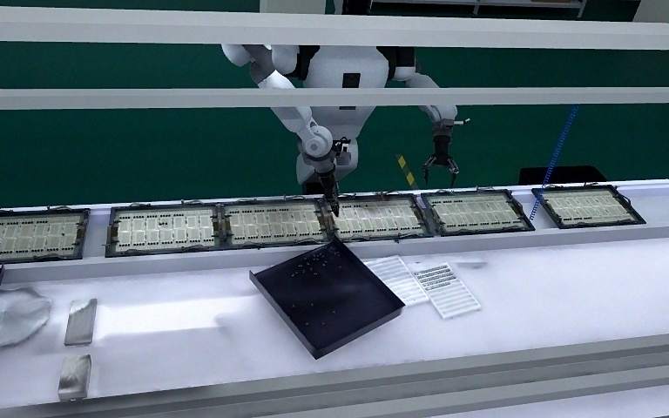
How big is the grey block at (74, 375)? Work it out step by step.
True span ≈ 11.8 cm
Edge pixels: (71, 399), (77, 355)
Span in pixels = √((77 - 71)² + (399 - 355)²) = 44 px
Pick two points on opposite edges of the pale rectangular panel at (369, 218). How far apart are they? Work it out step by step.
True span ≈ 30.4 cm
Edge pixels: (334, 220), (415, 216)
Span in pixels = √((415 - 334)² + (220 - 216)²) = 81 px
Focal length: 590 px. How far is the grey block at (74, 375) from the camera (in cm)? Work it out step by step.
Depth = focal length × true span / span in pixels = 590 × 11.8 / 44 = 158.2 cm
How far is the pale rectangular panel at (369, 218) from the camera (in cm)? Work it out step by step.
Depth = focal length × true span / span in pixels = 590 × 30.4 / 81 = 221.4 cm
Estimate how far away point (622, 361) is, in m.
1.806
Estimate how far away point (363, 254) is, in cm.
203.1
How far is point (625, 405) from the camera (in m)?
1.682
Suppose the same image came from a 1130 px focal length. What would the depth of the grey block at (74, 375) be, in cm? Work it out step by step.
Depth = focal length × true span / span in pixels = 1130 × 11.8 / 44 = 303.0 cm
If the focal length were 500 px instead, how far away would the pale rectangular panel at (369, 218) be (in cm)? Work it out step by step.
Depth = focal length × true span / span in pixels = 500 × 30.4 / 81 = 187.7 cm
